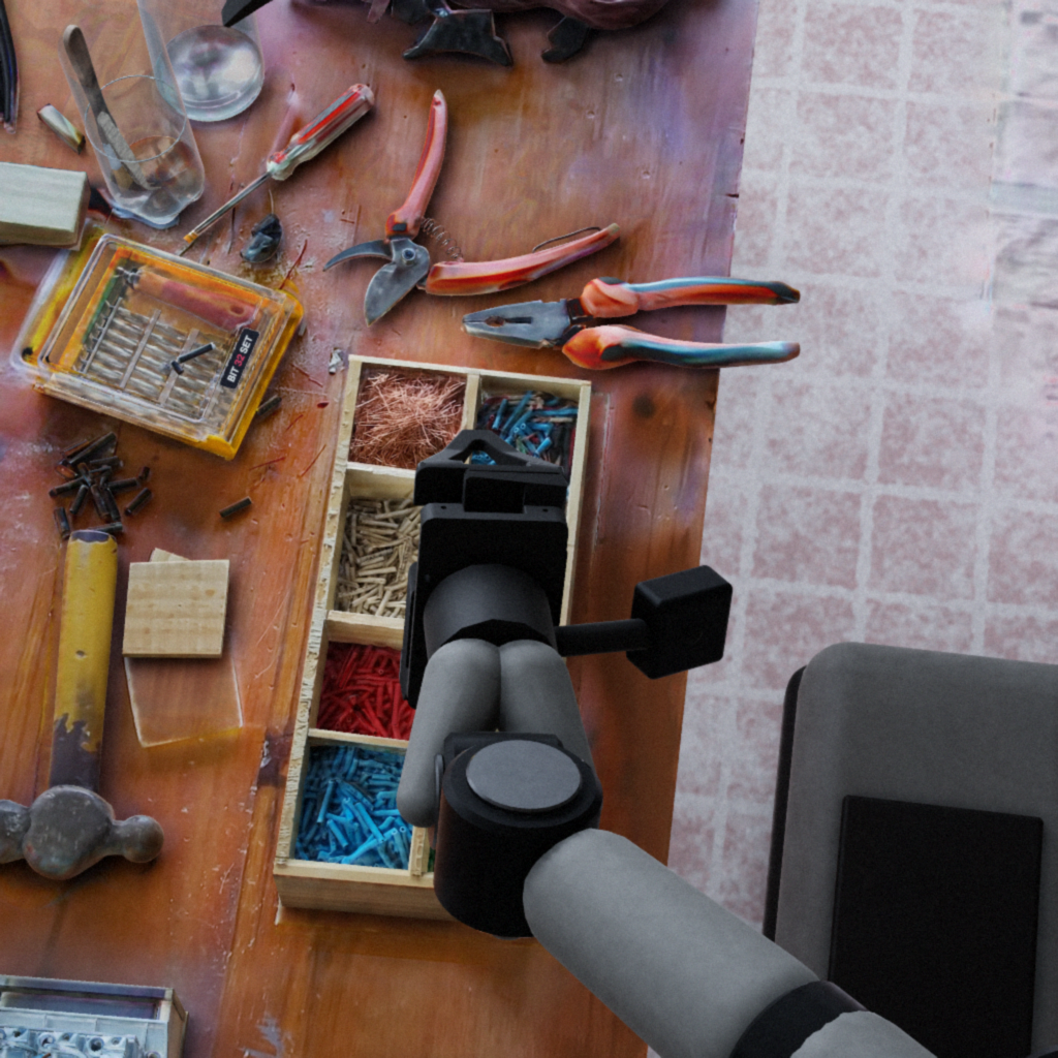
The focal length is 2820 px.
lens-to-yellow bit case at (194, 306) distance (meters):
1.6
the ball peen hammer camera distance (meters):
1.5
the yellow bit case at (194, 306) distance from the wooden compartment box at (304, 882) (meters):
0.4
